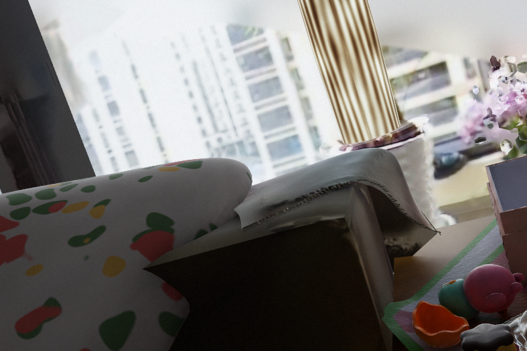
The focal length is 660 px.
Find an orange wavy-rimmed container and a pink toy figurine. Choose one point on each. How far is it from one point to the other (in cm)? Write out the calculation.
Orange wavy-rimmed container: at (426, 318), depth ≈ 53.4 cm
Pink toy figurine: at (498, 285), depth ≈ 50.6 cm
Gap across the image ≈ 5.3 cm
Depth gap = 53.4 − 50.6 = 2.8 cm
Straight-line distance = √(gap across the image² + depth gap²) = √(5.3² + 2.8²) = 6.0 cm
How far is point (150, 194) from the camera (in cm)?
66.4
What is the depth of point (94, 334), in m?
0.559
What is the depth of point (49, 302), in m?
0.588
